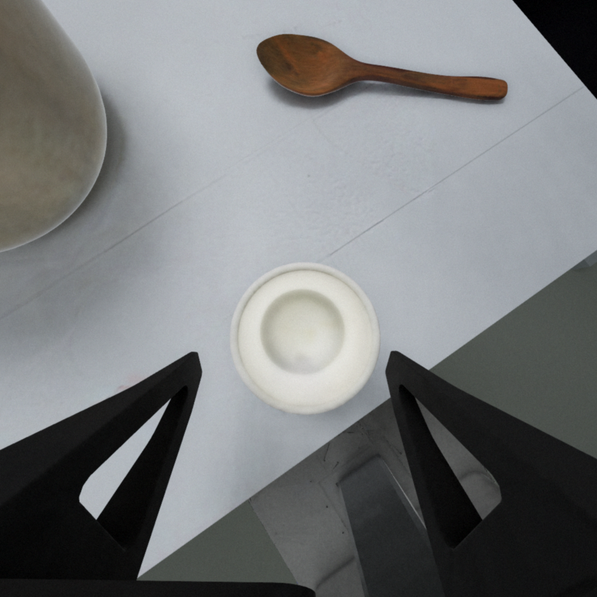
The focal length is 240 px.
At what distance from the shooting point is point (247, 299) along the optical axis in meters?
0.10

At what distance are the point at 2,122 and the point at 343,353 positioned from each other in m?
0.20

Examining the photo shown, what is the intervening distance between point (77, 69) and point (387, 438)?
712 millimetres

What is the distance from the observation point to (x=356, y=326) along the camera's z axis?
0.414 feet

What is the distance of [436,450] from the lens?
8.7 cm

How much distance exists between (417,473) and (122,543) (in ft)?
0.32

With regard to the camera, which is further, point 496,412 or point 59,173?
point 59,173

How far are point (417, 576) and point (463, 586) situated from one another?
392mm

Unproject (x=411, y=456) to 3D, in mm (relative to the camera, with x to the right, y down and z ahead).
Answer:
(43, 60, 90)

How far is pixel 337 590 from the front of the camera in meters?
0.49

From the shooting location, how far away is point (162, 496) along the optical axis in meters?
0.09

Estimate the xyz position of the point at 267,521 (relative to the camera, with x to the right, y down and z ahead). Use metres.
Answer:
(-0.071, 0.511, 0.542)

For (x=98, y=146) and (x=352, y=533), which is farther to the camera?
(x=352, y=533)

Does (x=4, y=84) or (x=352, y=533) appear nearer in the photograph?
(x=4, y=84)

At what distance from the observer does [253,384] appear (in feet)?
0.32

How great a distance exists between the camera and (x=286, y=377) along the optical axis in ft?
0.45

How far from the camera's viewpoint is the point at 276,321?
0.532 feet

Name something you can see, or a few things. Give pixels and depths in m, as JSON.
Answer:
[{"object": "brown wooden spoon", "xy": [318, 64], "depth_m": 0.181}, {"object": "small white ribbed cup", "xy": [290, 316], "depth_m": 0.162}]
